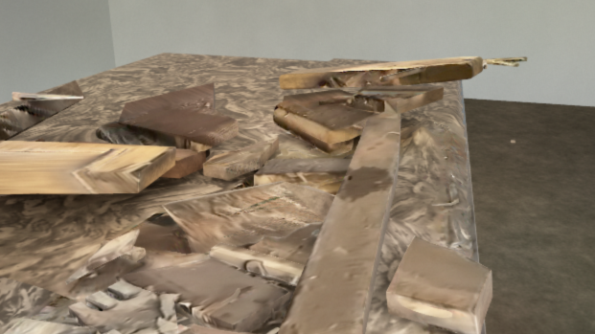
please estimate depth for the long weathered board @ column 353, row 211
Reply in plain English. Roughly 18.8 inches from the viewpoint.
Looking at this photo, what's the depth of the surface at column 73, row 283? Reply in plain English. I'd estimate 16.9 inches.
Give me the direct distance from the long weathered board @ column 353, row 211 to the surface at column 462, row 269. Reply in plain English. 4.0 inches or so.
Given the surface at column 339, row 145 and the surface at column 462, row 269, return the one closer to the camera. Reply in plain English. The surface at column 462, row 269 is nearer.
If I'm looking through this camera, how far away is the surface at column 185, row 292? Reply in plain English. I'd estimate 15.9 inches.
